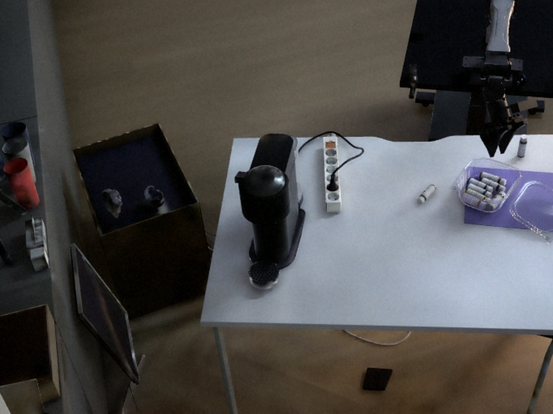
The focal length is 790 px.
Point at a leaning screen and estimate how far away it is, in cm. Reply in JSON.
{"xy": [88, 300], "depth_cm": 261.2}
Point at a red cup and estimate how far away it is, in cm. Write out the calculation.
Position in the image: (19, 175)
Endpoints: (13, 158), (28, 209)
Apparent size = sqrt((28 - 13)^2 + (209 - 158)^2) = 53 px
Physical size ≈ 16.8 cm
Depth = focal length * physical size / apparent size = 790 * 16.8 / 53 = 250.4 cm
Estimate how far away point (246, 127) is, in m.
4.01
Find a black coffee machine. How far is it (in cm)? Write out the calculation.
Position in the image: (259, 198)
Endpoints: (261, 137), (281, 268)
Apparent size = sqrt((281 - 261)^2 + (268 - 137)^2) = 133 px
Physical size ≈ 37.9 cm
Depth = focal length * physical size / apparent size = 790 * 37.9 / 133 = 225.1 cm
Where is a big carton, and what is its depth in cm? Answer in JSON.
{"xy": [168, 239], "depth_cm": 294.9}
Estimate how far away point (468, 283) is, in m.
2.16
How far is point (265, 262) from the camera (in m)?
2.25
